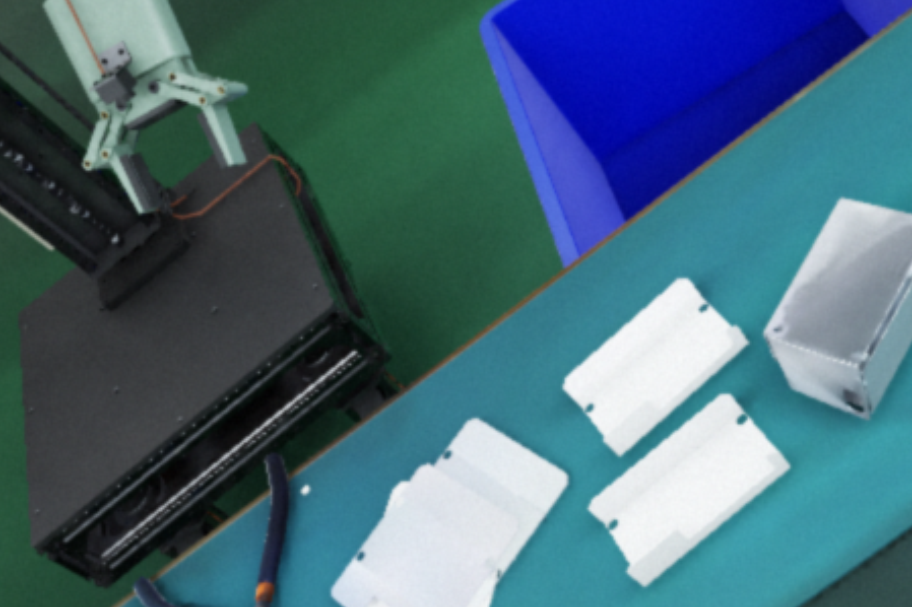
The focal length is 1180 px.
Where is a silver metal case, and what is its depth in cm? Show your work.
Location: (852, 293)
Edge pixels: (806, 394), (905, 213)
Apparent size = √((905 - 806)² + (394 - 213)²) = 206 px
Actual size ≈ 11.1 cm
Depth = focal length · actual size / apparent size = 1180 · 11.1 / 206 = 63.6 cm
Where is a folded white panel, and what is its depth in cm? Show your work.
Location: (673, 518)
Edge pixels: (617, 544), (758, 428)
Apparent size = √((758 - 617)² + (544 - 428)²) = 183 px
Actual size ≈ 9.9 cm
Depth = focal length · actual size / apparent size = 1180 · 9.9 / 183 = 63.8 cm
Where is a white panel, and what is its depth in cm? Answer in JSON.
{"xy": [411, 543], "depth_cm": 71.4}
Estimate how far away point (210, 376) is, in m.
1.624
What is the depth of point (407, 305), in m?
2.091
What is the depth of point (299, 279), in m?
1.658
